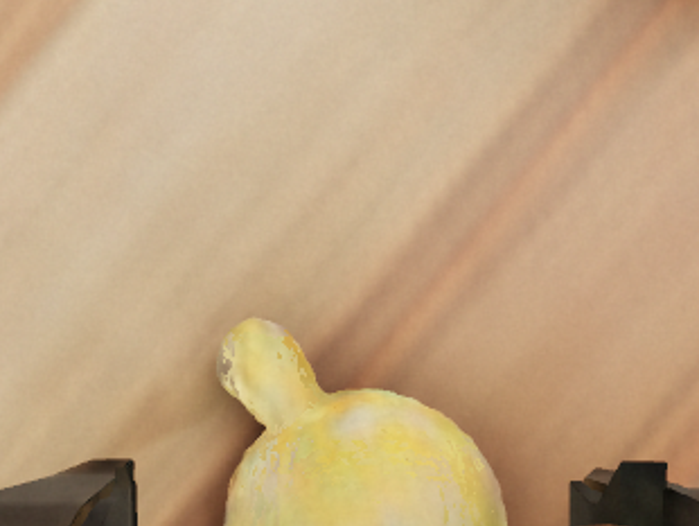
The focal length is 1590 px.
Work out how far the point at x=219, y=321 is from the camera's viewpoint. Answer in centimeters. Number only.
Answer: 24.6
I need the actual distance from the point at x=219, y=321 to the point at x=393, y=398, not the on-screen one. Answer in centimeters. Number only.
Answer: 3.5
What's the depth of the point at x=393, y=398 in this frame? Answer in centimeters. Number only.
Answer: 22.5
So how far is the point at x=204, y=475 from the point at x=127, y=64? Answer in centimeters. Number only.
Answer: 6.4
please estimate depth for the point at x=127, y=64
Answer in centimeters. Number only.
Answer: 24.3
